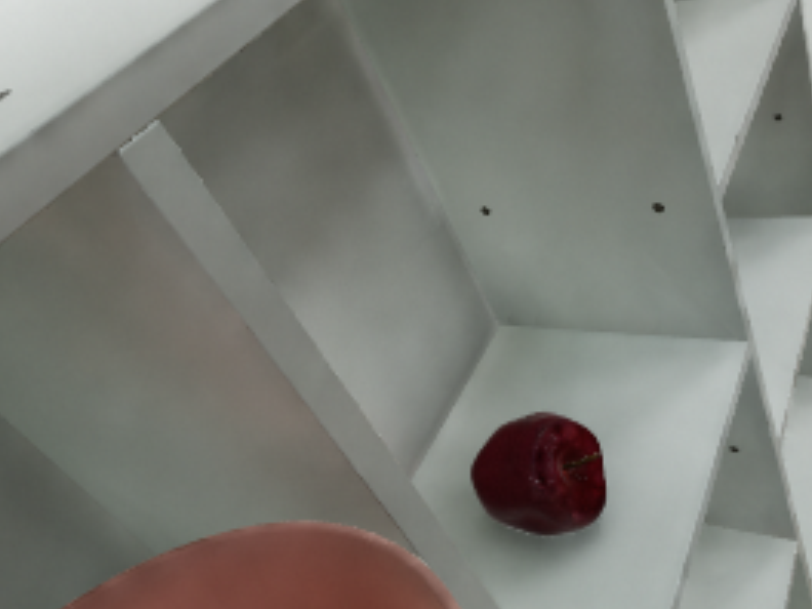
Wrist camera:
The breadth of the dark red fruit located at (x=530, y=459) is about 3 in.
